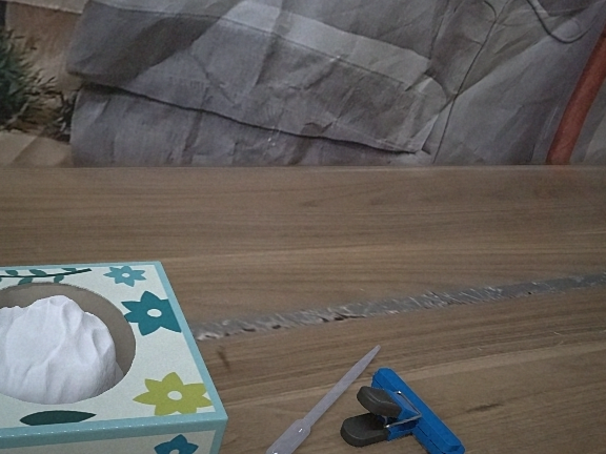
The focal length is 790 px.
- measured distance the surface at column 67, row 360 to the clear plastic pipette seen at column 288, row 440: 7.8 in
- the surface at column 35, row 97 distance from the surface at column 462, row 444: 17.6 in
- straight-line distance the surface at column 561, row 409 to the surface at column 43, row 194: 17.6 in
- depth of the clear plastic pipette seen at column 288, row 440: 17.7 in
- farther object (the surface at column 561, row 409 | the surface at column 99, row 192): the surface at column 99, row 192
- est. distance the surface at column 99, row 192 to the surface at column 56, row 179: 1.7 in
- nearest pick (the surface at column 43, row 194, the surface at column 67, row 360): the surface at column 67, row 360
